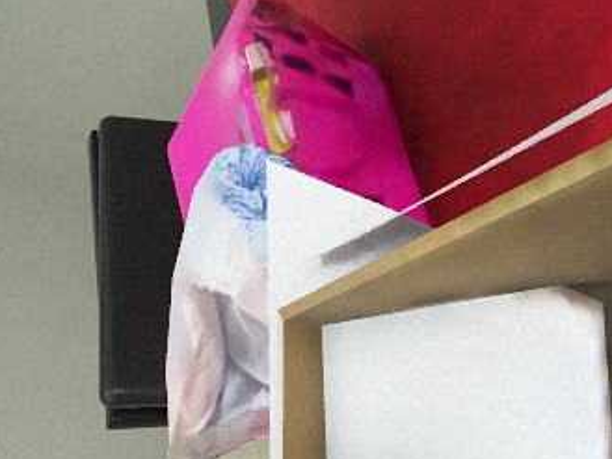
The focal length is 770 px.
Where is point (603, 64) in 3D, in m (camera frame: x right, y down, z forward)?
(0.153, -0.085, 0.404)

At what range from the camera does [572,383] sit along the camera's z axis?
104 millimetres

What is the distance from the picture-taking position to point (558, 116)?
429mm

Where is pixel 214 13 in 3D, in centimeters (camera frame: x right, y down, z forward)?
(-12.2, -28.7, 106.7)

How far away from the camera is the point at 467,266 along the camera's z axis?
103 mm

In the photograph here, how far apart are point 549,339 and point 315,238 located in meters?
0.05

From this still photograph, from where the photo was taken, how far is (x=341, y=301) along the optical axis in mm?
121

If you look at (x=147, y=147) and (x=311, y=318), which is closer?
(x=311, y=318)

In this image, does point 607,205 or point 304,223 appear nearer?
point 607,205

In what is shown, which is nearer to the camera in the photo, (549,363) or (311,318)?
(549,363)

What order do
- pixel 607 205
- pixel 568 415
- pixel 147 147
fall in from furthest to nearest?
pixel 147 147 > pixel 568 415 > pixel 607 205

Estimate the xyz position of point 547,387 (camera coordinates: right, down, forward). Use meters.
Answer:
(0.034, 0.022, 0.107)

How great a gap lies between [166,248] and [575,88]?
52.6cm

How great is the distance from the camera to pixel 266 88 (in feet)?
1.56

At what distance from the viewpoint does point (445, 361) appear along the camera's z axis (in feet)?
0.39

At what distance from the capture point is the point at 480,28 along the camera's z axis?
0.51m

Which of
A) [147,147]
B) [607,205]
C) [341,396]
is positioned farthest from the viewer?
[147,147]

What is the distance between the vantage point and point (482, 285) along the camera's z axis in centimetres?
11.1

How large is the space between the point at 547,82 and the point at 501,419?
36.6 centimetres

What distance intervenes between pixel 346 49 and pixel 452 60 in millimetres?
96

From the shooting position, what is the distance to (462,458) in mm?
113

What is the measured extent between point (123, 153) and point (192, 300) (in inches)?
19.26
